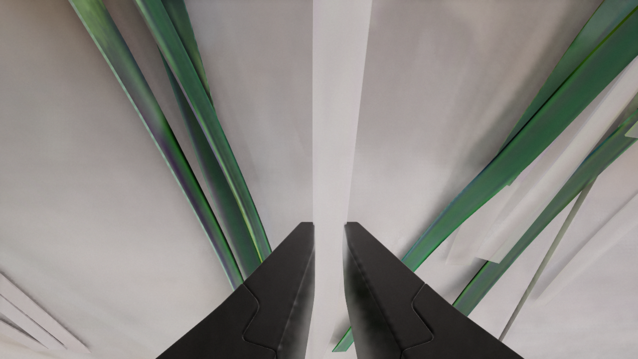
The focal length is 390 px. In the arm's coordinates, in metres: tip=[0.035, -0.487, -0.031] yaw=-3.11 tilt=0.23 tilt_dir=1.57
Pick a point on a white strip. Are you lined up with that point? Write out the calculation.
White strip: at (15, 336)
Going straight down, the gripper lands at: (330, 185)
Gap right in the image: about -0.163 m
Gap up in the image: about -0.116 m
Image right, in the arm's axes = (cos(yaw), sin(yaw)) = (cos(-3.11), sin(-3.11)) = (-1.000, -0.032)
Image up, in the arm's axes = (-sin(yaw), cos(yaw)) = (0.032, -1.000)
Move = gap right * image right + gap up * image up = -0.163 * (-1.000, -0.032) + (-0.116) * (0.032, -1.000) = (0.159, 0.121) m
Goal = tip + move = (0.035, -0.487) + (0.159, 0.121) = (0.194, -0.366) m
Length of the move = sqrt(0.159^2 + 0.121^2) = 0.200 m
Lined up (within 0.02 m)? 0.200 >= 0.02, so no
